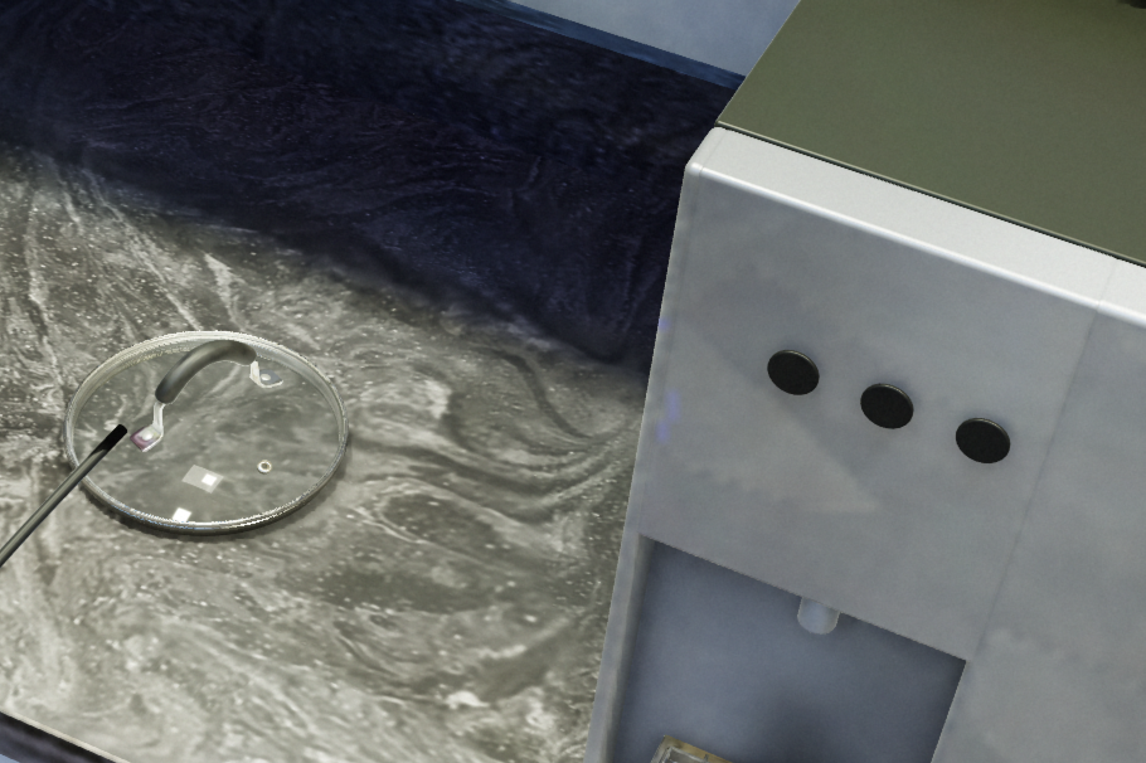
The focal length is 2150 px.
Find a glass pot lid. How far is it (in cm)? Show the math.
Location: (212, 394)
Opposite edges: (62, 433), (348, 433)
Apparent size = 348 - 62 = 286 px
Actual size ≈ 16.7 cm
Depth = focal length * actual size / apparent size = 2150 * 16.7 / 286 = 125.5 cm
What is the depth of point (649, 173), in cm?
148.5
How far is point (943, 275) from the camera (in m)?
0.808
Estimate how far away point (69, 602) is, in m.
1.180
